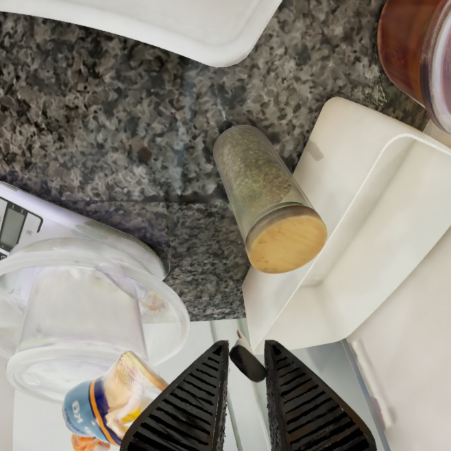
Input: Could you work out how far sideways the hand must move to line up with the spice jar located at column 305, row 238?
Output: 39 mm right
Input: Estimate how far from the lens the spice jar located at column 305, row 238 is.
Output: 188 mm
